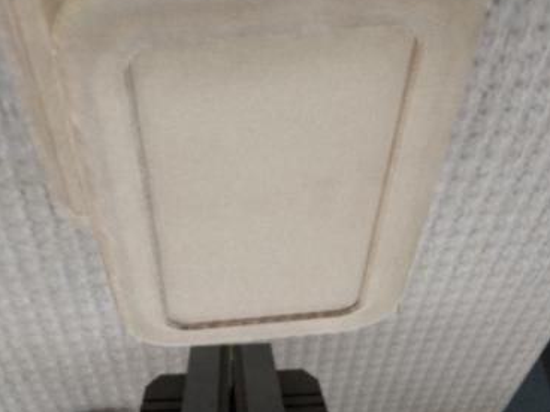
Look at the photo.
**Question:** Can you estimate how far pixel x=111, y=366 is from pixel x=47, y=9, in millimeters? Answer in JSON.
**Answer:** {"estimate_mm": 267}

**Question:** Can you estimate how far pixel x=105, y=9 is from pixel x=215, y=332, in millimeters? Answer in JSON.
**Answer:** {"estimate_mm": 132}

**Question:** Can you estimate how far pixel x=375, y=79 is from pixel x=136, y=133, in millimeters? Answer in JSON.
**Answer:** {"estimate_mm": 50}

**Question:** How far away does pixel x=337, y=254 sit from the point where this was shot, in millimeters? Answer in JSON.
**Answer:** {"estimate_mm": 249}

